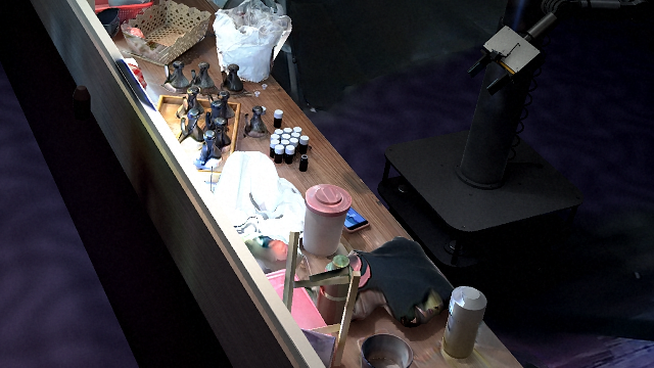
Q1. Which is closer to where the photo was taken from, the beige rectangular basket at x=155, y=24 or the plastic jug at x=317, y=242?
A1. plastic jug

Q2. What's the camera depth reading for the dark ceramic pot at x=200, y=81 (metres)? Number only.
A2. 2.86

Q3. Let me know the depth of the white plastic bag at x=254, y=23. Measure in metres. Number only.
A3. 3.08

